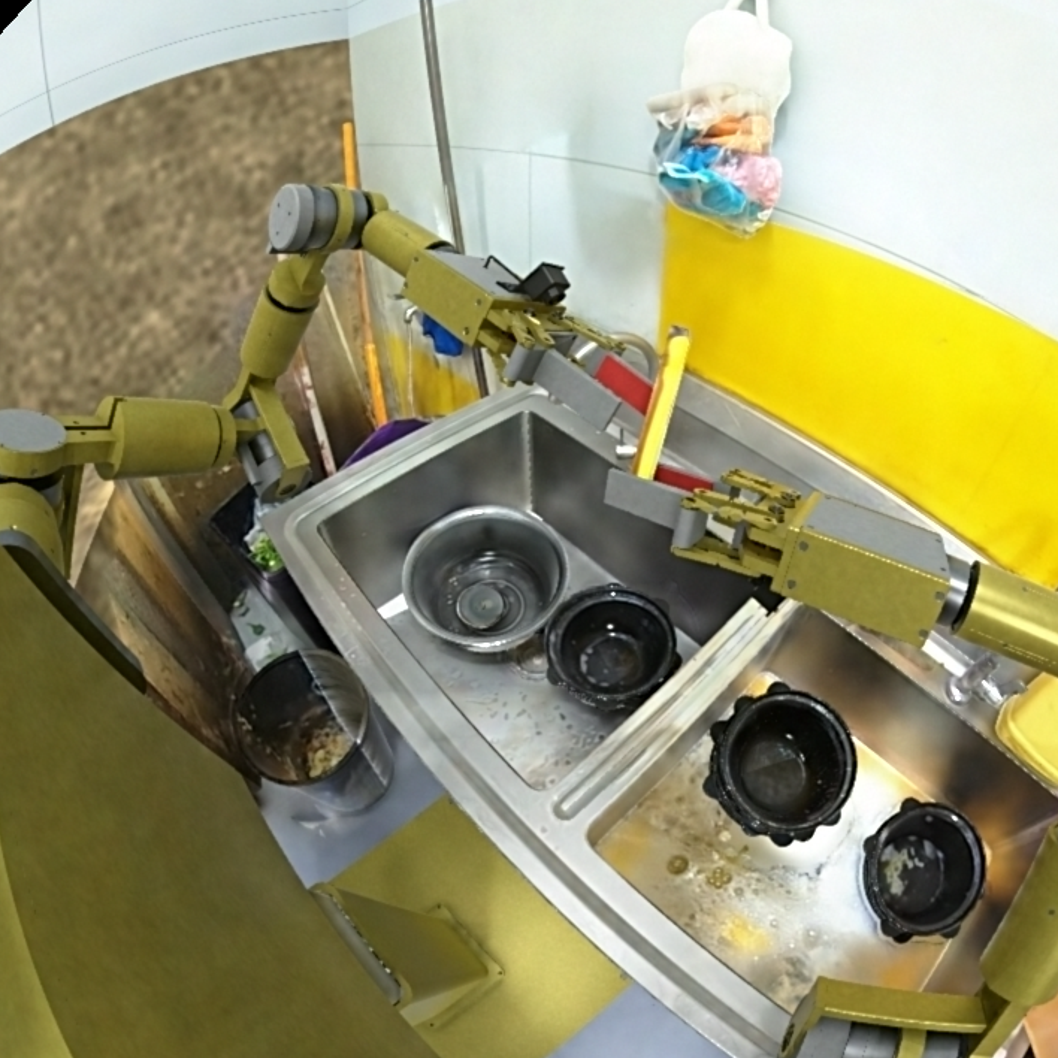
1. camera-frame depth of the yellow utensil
Roughly 320 millimetres
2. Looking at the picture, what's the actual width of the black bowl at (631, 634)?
Roughly 195 millimetres
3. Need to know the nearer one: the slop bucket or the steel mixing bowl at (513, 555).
The steel mixing bowl
